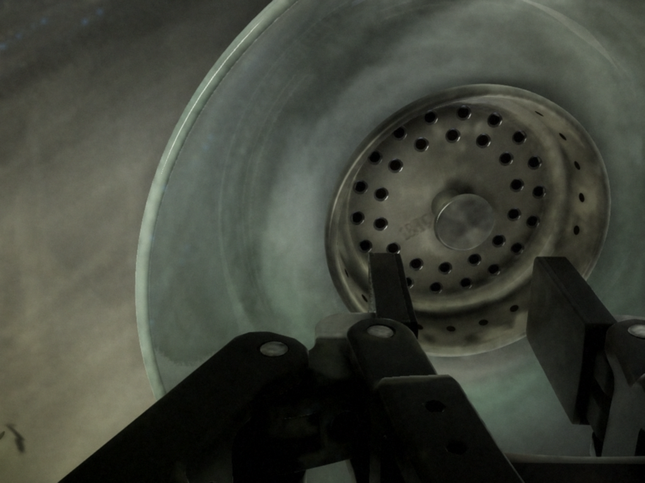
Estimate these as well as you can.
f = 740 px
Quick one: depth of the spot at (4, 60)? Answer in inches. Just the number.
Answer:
7.8
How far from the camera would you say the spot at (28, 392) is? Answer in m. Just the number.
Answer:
0.242
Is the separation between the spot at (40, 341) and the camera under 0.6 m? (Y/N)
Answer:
Y
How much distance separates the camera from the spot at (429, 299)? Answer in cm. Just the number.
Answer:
23.8
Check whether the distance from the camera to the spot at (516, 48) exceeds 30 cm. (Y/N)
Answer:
N
